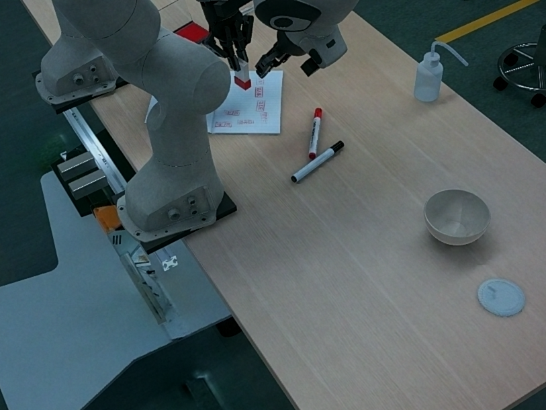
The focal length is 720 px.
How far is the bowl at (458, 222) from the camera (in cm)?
127.9
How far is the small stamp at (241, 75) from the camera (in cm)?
162.0
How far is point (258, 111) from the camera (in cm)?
164.0
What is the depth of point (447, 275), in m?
1.305
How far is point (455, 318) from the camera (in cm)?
124.7
